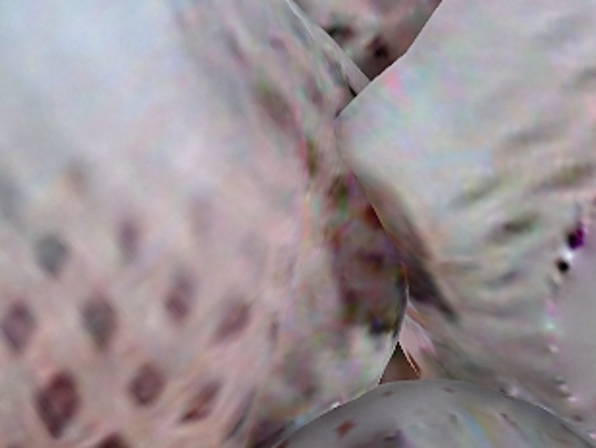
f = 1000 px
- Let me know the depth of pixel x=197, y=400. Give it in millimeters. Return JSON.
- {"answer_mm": 124}
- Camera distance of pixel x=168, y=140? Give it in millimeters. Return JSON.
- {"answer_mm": 118}
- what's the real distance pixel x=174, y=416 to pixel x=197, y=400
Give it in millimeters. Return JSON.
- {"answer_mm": 3}
